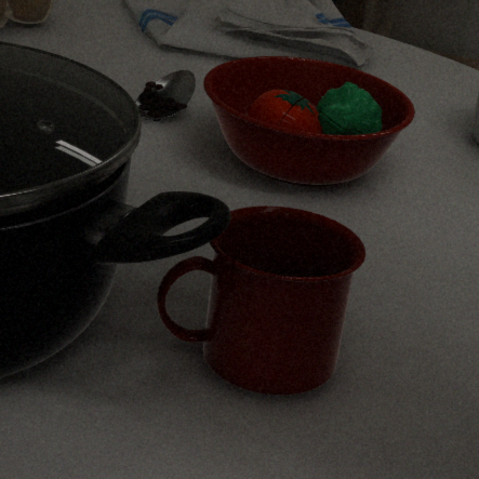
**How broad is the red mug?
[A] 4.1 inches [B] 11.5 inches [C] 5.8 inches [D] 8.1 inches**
A

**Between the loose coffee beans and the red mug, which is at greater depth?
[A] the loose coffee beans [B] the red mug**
A

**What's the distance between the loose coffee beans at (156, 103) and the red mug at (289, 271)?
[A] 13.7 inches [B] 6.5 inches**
A

